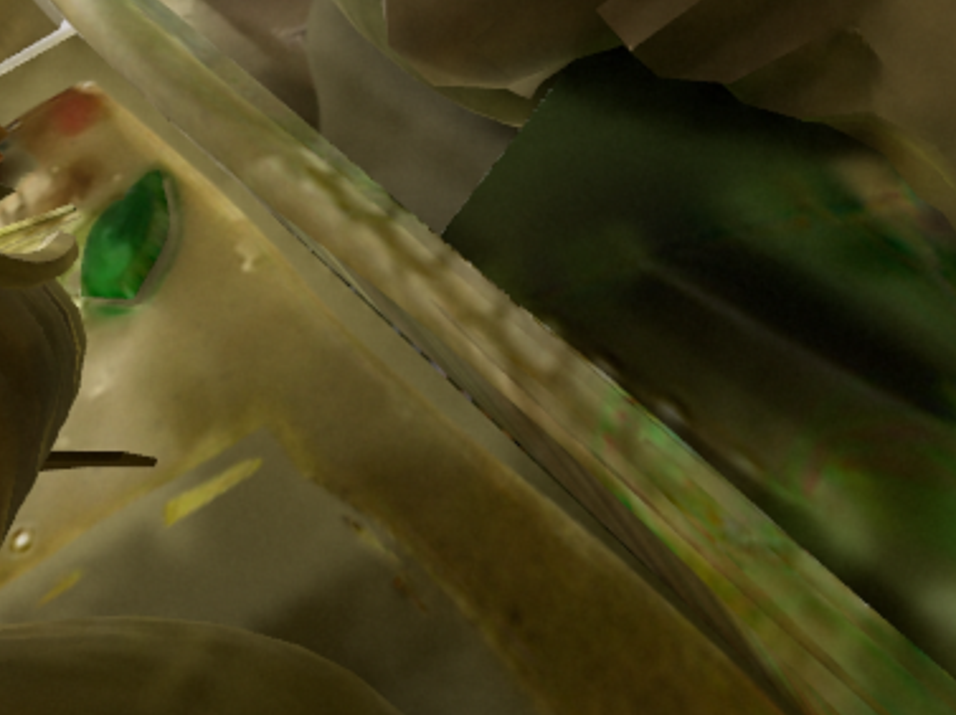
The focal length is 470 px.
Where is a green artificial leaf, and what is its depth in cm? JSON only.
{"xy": [128, 262], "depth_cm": 12.6}
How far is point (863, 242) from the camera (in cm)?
8.1
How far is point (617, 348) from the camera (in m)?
0.075
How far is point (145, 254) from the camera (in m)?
0.128
